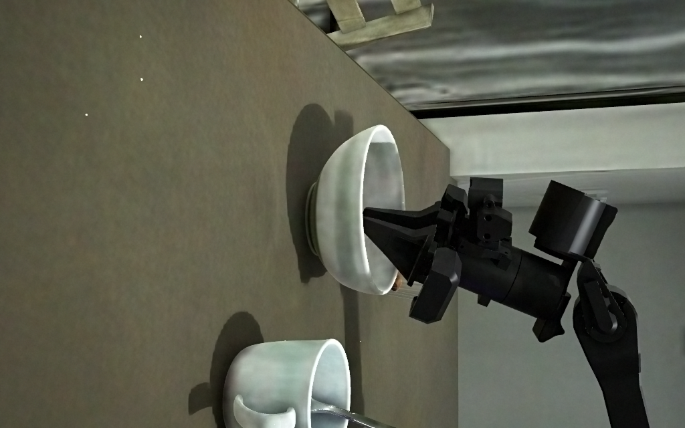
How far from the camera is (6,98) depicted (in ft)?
1.12

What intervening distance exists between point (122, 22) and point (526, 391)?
189.5 centimetres

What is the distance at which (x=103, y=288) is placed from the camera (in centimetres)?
40.6

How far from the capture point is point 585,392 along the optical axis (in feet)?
6.70

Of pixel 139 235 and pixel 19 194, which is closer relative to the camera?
pixel 19 194

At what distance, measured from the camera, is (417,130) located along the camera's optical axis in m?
1.19

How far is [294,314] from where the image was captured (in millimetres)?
671

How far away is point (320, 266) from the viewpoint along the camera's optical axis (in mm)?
740

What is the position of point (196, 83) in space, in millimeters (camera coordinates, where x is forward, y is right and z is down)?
(509, -102, -91)

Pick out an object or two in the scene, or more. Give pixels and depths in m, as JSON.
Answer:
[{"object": "spoon", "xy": [372, 422], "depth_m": 0.582}, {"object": "white bowl", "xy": [349, 178], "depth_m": 0.641}]

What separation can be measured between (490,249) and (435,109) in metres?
0.87

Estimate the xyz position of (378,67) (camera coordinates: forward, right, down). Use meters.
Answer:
(1.468, 0.074, -0.295)

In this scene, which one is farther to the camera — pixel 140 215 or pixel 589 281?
pixel 589 281

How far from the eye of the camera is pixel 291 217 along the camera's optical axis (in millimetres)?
669

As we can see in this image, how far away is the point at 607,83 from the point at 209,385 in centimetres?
106.3

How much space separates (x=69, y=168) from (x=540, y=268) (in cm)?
45.8

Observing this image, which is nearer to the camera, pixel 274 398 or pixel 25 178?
pixel 25 178

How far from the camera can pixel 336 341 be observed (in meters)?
0.55
